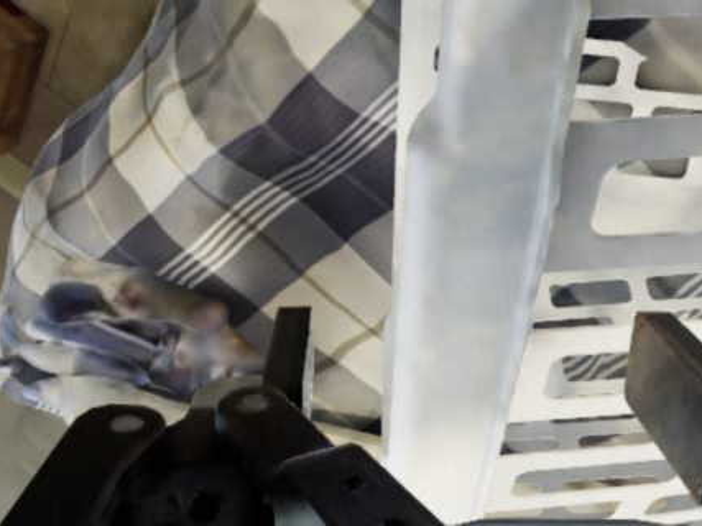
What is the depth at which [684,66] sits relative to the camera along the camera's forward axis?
1.734 ft

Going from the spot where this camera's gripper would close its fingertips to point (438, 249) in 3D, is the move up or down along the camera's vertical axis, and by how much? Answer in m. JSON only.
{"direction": "up", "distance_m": 0.019}

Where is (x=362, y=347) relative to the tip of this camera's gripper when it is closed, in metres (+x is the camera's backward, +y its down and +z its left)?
(-0.714, 0.081, 0.013)

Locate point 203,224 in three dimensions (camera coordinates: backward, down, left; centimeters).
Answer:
(-83.1, -4.2, 16.0)

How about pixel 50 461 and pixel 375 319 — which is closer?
pixel 50 461

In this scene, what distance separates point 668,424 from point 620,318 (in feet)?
1.346

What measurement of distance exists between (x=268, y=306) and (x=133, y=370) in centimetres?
24.5

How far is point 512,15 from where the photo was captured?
0.126 metres

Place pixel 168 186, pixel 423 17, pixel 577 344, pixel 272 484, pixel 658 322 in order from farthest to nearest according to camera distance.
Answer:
pixel 168 186 → pixel 423 17 → pixel 577 344 → pixel 658 322 → pixel 272 484

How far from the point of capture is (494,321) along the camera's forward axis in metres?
0.171

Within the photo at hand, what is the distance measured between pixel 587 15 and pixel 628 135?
2.07 inches

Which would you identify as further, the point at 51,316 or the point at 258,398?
the point at 51,316

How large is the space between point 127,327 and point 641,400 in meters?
0.868

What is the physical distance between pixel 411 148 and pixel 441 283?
3.1 cm

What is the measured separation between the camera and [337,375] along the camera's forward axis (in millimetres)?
926

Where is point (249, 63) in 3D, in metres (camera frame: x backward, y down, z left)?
(-0.694, -0.180, 0.092)

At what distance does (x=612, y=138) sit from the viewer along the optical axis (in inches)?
6.65

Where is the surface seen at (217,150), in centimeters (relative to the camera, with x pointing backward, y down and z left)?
(-74.7, -10.9, 12.9)

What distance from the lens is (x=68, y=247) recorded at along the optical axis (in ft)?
3.109

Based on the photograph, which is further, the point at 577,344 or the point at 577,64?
the point at 577,344

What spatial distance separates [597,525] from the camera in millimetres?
97

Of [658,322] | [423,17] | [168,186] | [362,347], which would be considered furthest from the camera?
[362,347]

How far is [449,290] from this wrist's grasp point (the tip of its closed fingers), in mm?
12

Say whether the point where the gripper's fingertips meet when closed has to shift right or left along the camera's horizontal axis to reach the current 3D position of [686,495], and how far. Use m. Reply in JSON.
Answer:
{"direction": "right", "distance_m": 0.160}

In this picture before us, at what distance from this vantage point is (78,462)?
0.102 metres

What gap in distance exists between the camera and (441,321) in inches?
6.84
